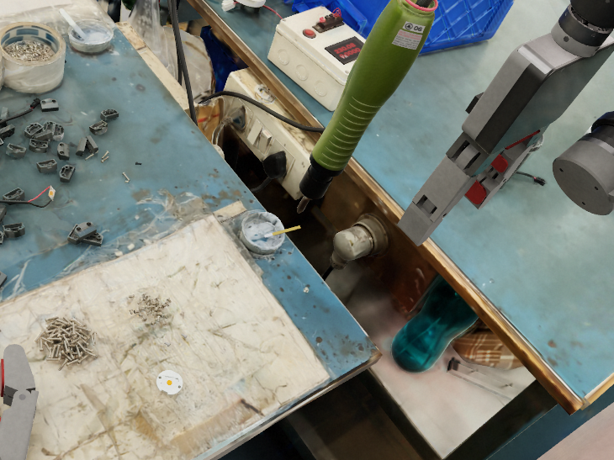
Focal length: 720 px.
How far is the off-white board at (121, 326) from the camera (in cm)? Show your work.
True size ≈ 26.9 cm
Edge pixels: (80, 257), (197, 455)
Size in pixels = √((197 - 80)² + (455 - 257)²) = 230 px
Depth = focal length × true size / size in pixels = 720 × 26.9 / 230 = 84.2 cm
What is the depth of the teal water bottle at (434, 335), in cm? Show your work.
True size ≈ 7.3 cm
Edge pixels: (414, 316), (446, 347)
Size in pixels = √((446 - 414)² + (347 - 316)²) = 45 px
Depth = focal length × true size / size in pixels = 720 × 7.3 / 45 = 116.8 cm
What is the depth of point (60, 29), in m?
1.13
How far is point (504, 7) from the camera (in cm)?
141.7
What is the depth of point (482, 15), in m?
1.40
